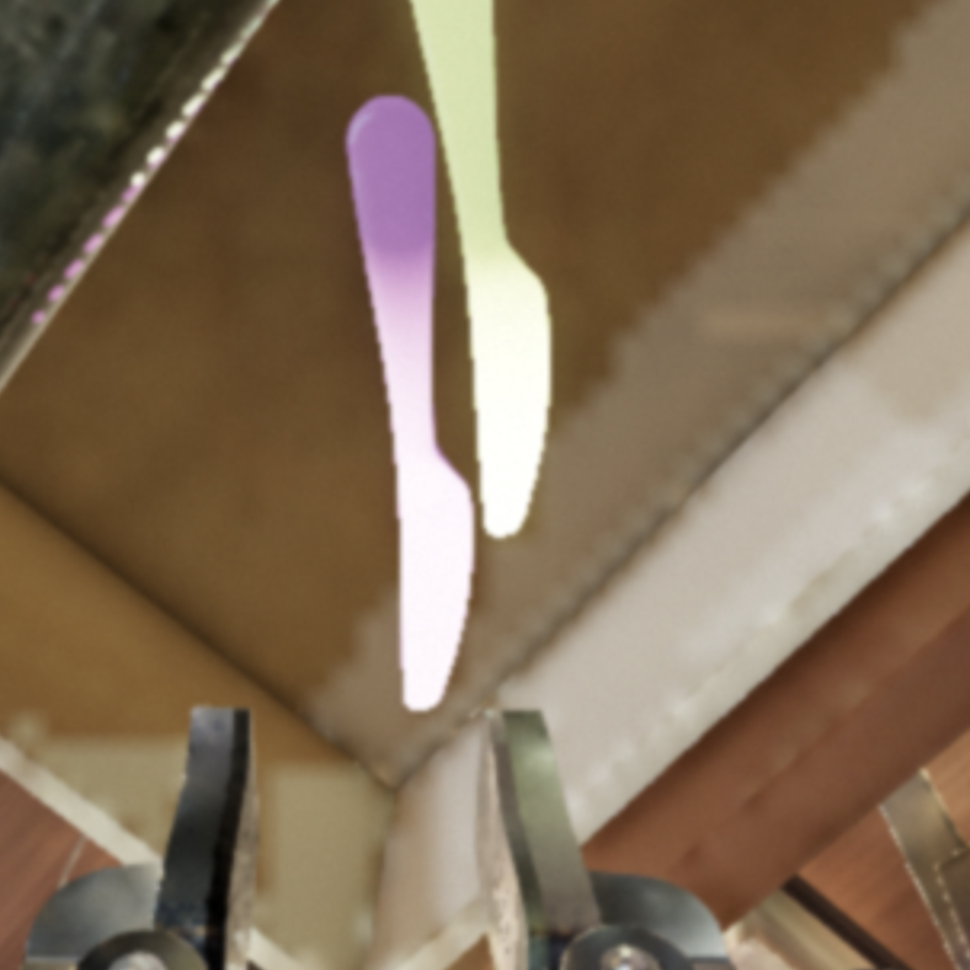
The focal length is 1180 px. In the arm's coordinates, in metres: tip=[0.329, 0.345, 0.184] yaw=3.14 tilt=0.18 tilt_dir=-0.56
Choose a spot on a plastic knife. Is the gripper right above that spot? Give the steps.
Plastic knife: at (510, 337)
Where the gripper would land: (452, 396)
Offset right in the picture: about 0.015 m
Offset up in the picture: about 0.018 m
Picture right, in the arm's axes = (cos(yaw), sin(yaw)) = (cos(3.14), sin(3.14)) = (-1.000, 0.002)
Picture up, in the arm's axes = (-sin(yaw), cos(yaw)) = (-0.002, -1.000)
Move = offset right * picture right + offset up * picture up = 0.015 * (-1.000, 0.002) + 0.018 * (-0.002, -1.000) = (-0.015, -0.018) m
New position = tip + move = (0.329, 0.345) + (-0.015, -0.018) = (0.314, 0.327) m
Length of the move = sqrt((-0.015)^2 + (-0.018)^2) = 0.023 m
Lined up (within 0.02 m)? 0.023 >= 0.02, so no
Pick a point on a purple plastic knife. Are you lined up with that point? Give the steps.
Purple plastic knife: at (404, 244)
Where the gripper would land: (452, 396)
Offset right in the picture: about -0.013 m
Offset up in the picture: about 0.042 m
Picture right, in the arm's axes = (cos(yaw), sin(yaw)) = (cos(3.14), sin(3.14)) = (-1.000, 0.002)
Picture up, in the arm's axes = (-sin(yaw), cos(yaw)) = (-0.002, -1.000)
Move = offset right * picture right + offset up * picture up = -0.013 * (-1.000, 0.002) + 0.042 * (-0.002, -1.000) = (0.013, -0.042) m
New position = tip + move = (0.329, 0.345) + (0.013, -0.042) = (0.342, 0.303) m
Length of the move = sqrt(0.013^2 + (-0.042)^2) = 0.044 m
Lined up (within 0.02 m)? 0.044 >= 0.02, so no
